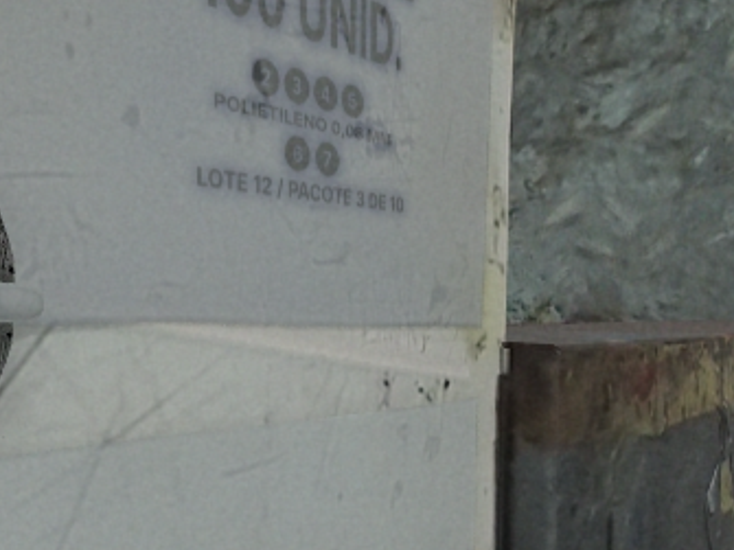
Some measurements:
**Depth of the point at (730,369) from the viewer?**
From the viewpoint of this photo, the point at (730,369) is 56.0cm away.

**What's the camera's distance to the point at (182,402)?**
The depth of the point at (182,402) is 24.0cm.

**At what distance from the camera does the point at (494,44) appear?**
Relative to the camera, the point at (494,44) sits at a depth of 38.4cm.

